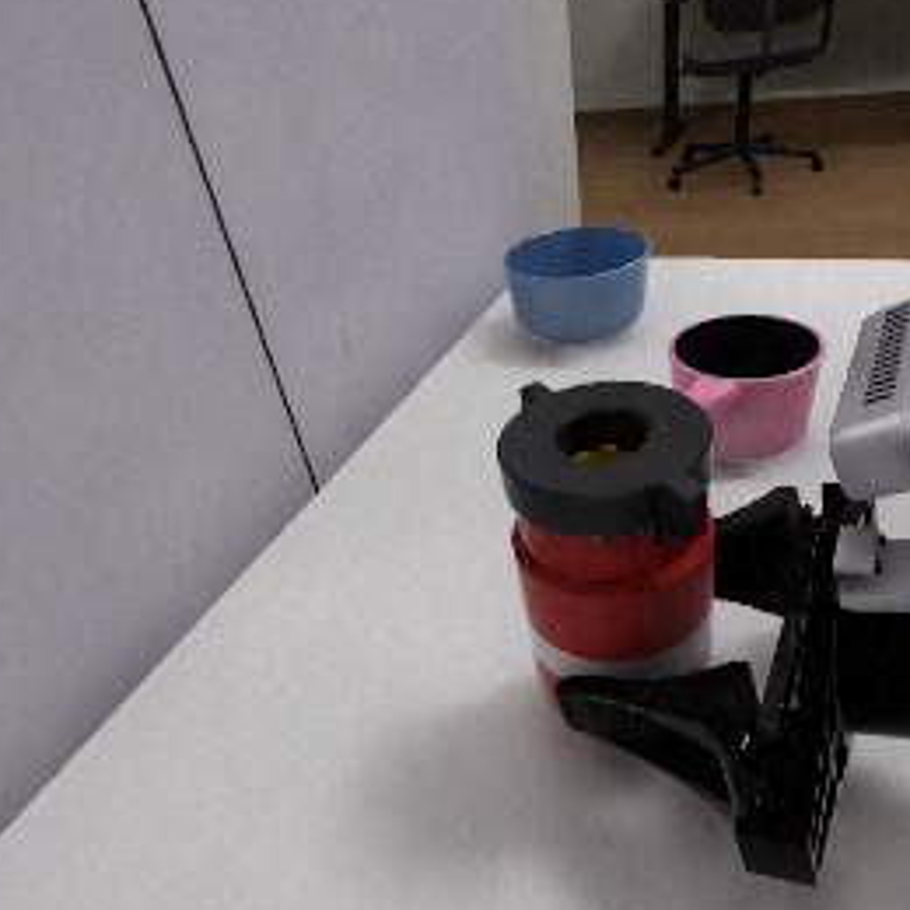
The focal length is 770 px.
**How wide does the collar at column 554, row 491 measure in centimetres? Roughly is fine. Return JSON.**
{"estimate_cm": 7}

